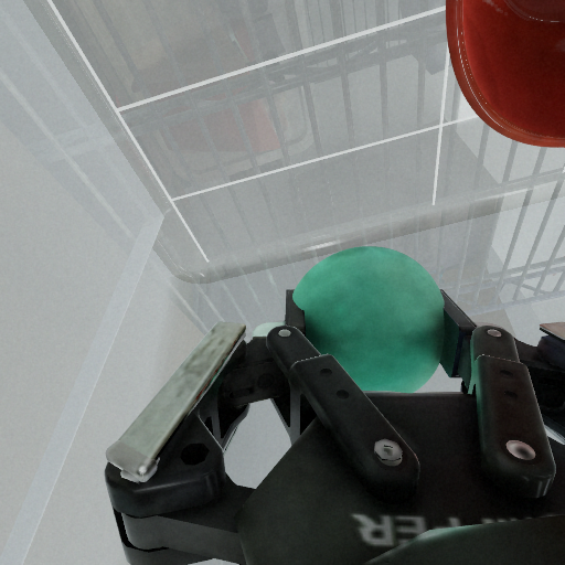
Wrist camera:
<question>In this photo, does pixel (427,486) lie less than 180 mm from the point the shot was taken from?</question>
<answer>Yes</answer>
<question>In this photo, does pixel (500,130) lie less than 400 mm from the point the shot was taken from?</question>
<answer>Yes</answer>
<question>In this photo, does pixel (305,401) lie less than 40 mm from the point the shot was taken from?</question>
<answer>No</answer>
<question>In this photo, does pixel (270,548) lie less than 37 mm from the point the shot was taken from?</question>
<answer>No</answer>
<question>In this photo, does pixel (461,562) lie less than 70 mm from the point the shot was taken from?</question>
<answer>Yes</answer>
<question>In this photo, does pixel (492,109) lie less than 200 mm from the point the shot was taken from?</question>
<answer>Yes</answer>
